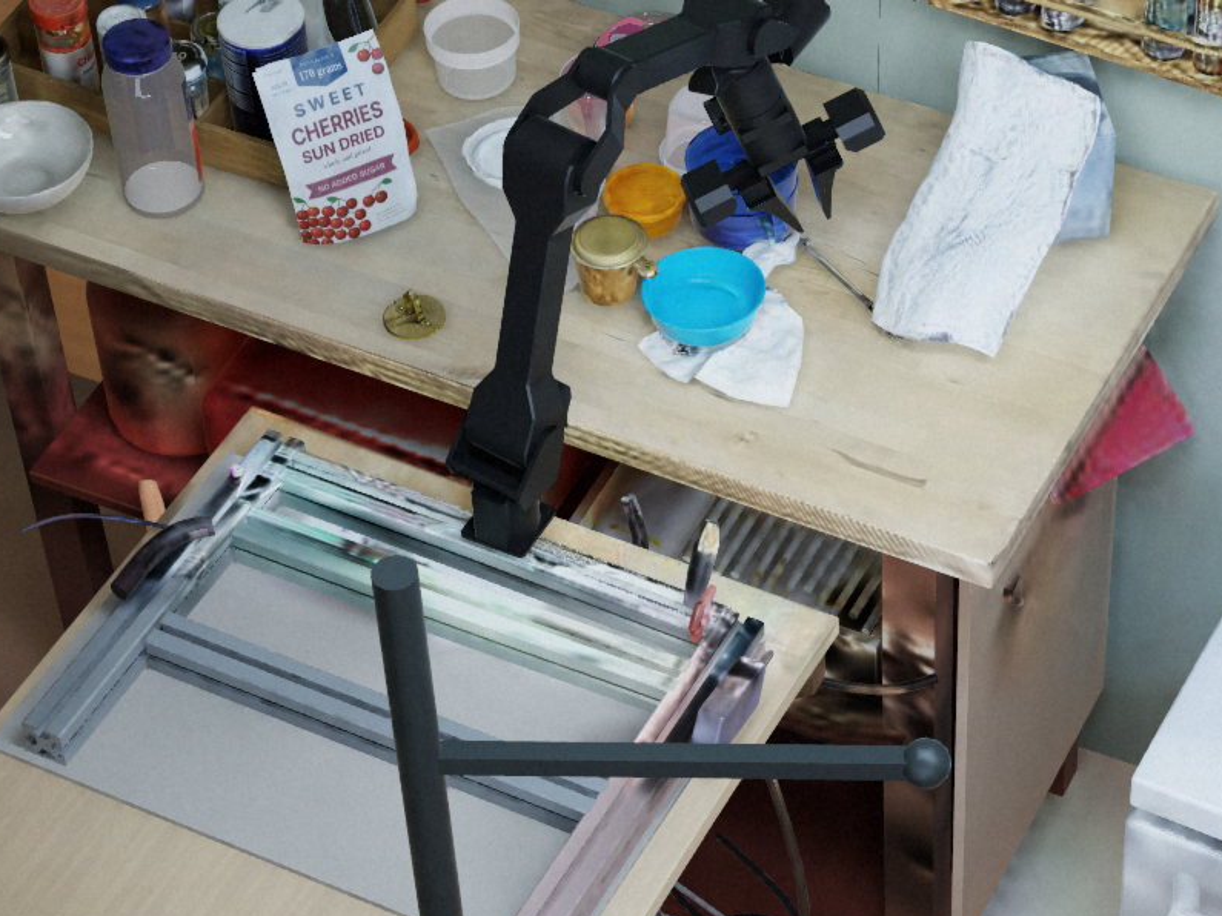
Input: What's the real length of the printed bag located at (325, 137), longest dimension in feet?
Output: 0.6 ft
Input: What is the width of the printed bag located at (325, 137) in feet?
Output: 0.4 ft
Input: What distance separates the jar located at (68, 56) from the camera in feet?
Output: 12.5 ft
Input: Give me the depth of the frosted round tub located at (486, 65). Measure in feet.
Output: 12.5 ft
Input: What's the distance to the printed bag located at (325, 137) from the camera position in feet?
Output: 12.0 ft
